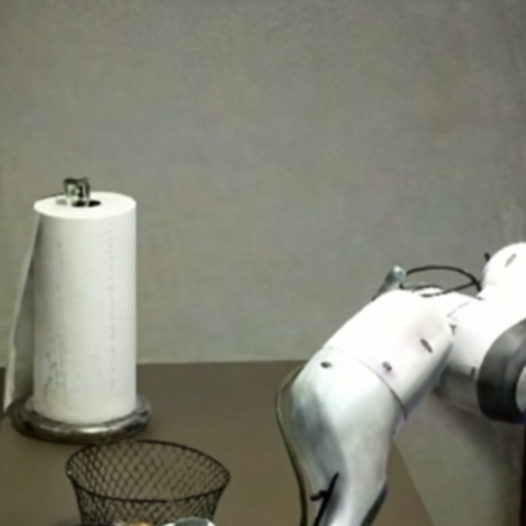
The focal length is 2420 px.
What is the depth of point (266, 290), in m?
4.077
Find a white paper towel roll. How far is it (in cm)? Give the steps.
Location: (96, 355)
Edges: (69, 205), (69, 422)
Size in pixels = 422 - 205 = 217 px
True size ≈ 28.8 cm
Distance = focal length × true size / size in pixels = 2420 × 28.8 / 217 = 321.2 cm
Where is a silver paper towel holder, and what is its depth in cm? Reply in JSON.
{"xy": [28, 424], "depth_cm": 319.3}
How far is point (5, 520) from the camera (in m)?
2.932
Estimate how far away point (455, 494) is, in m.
4.208
